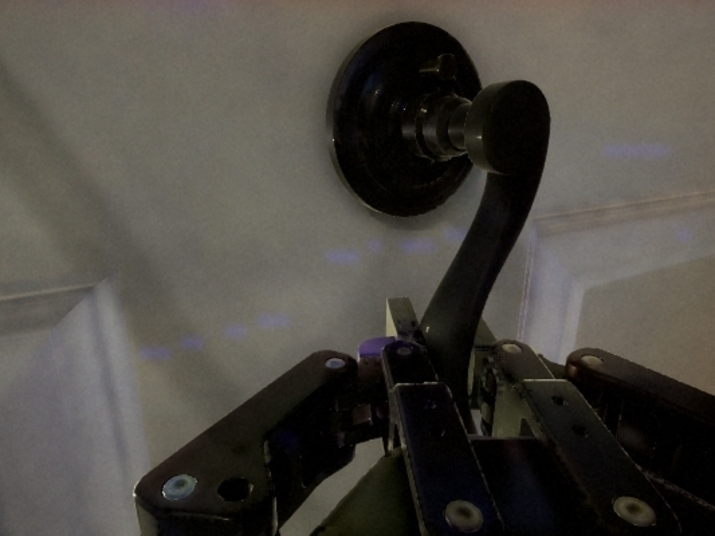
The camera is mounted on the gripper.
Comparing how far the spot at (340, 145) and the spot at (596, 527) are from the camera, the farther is the spot at (340, 145).
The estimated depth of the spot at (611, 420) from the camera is 13 centimetres.
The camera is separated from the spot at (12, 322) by 14 centimetres.
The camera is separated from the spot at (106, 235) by 13 centimetres.
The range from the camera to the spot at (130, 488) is 17 centimetres.
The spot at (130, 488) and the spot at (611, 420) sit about 16 centimetres from each other.
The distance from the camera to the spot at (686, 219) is 30 centimetres.
